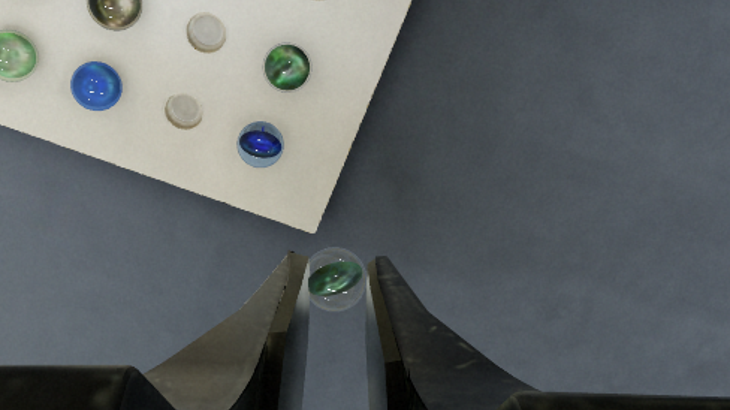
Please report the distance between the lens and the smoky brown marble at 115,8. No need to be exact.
17 centimetres.
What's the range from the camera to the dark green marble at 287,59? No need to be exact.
17 centimetres from the camera.
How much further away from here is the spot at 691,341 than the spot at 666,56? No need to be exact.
The gap is 4 centimetres.
